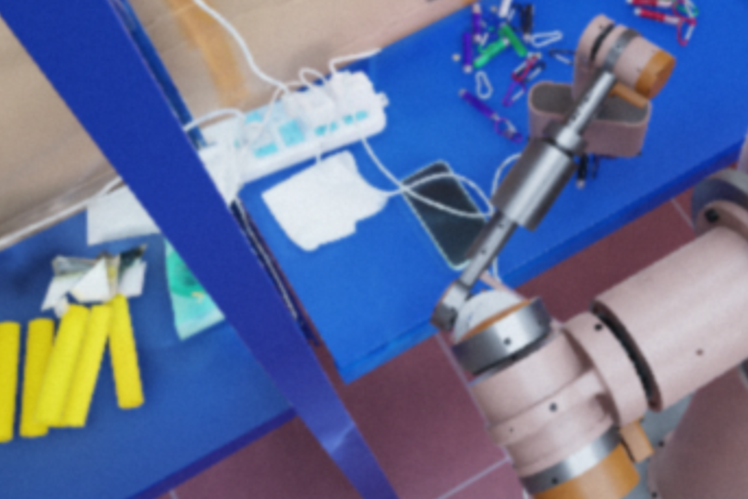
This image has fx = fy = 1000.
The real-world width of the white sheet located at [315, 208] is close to 12cm.
